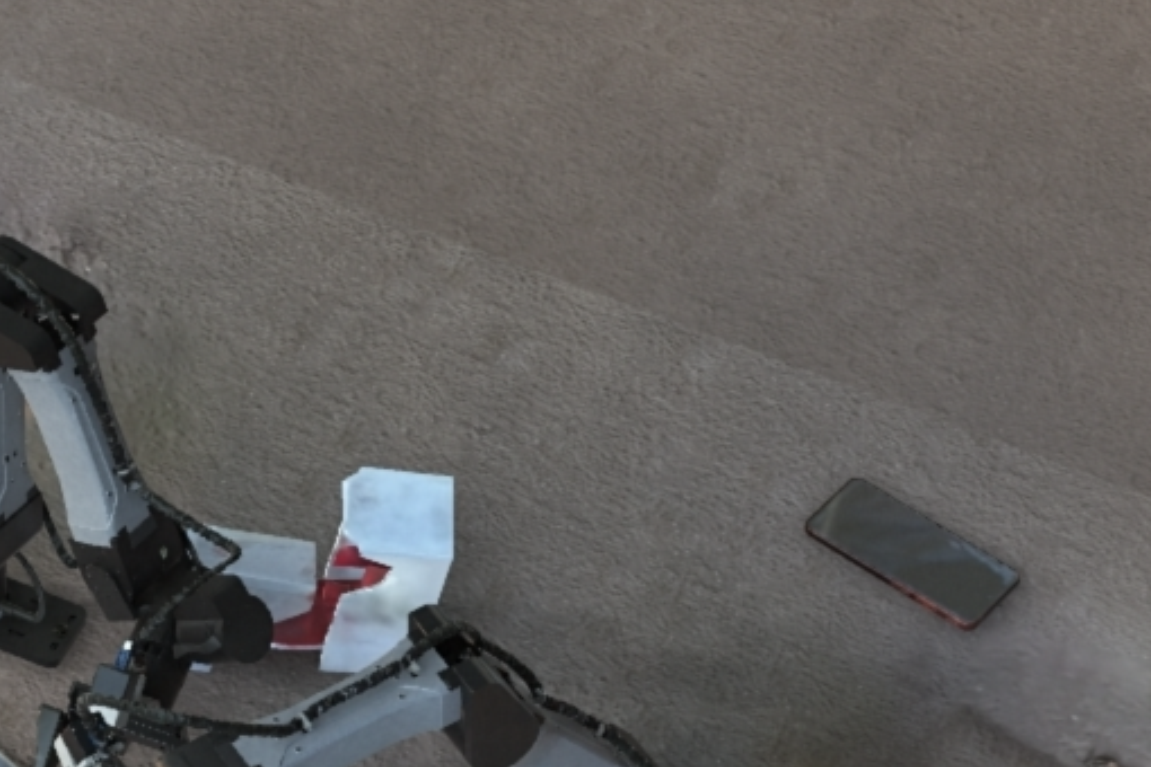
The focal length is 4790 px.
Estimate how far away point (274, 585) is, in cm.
407.5
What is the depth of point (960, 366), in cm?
441.7
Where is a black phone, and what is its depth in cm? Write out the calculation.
Pixel: (874, 533)
Edge pixels: (826, 502), (997, 604)
Apparent size = sqrt((997 - 826)^2 + (604 - 502)^2) = 199 px
Actual size: about 18.4 cm
Depth = focal length * actual size / apparent size = 4790 * 18.4 / 199 = 442.9 cm
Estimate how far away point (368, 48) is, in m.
4.630
